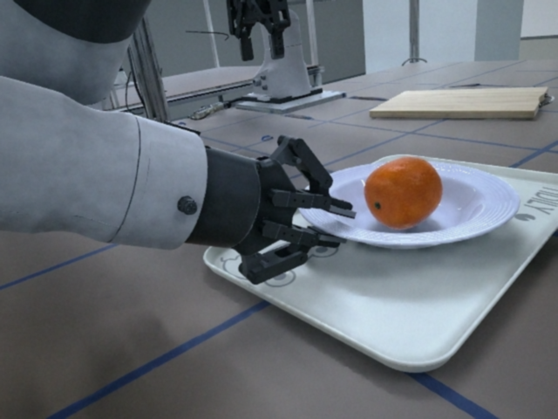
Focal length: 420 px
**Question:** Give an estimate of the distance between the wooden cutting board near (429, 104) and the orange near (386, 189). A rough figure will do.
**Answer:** 62 cm

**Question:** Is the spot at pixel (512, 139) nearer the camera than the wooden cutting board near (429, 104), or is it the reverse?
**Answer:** The spot at pixel (512, 139)

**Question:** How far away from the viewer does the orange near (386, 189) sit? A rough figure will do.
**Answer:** 41 cm

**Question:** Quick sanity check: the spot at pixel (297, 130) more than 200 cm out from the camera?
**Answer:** No

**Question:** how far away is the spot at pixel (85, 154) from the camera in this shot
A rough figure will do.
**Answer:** 23 cm

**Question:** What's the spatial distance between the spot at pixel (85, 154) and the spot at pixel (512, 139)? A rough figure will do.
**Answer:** 68 cm

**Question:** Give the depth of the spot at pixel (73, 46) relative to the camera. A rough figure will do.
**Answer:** 25 cm

